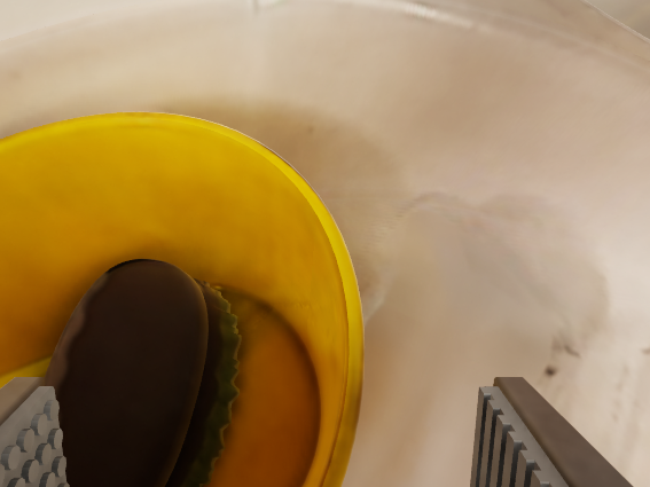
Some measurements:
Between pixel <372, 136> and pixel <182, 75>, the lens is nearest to pixel <182, 75>.
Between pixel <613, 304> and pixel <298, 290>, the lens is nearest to pixel <298, 290>.
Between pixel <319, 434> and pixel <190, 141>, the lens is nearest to pixel <190, 141>.
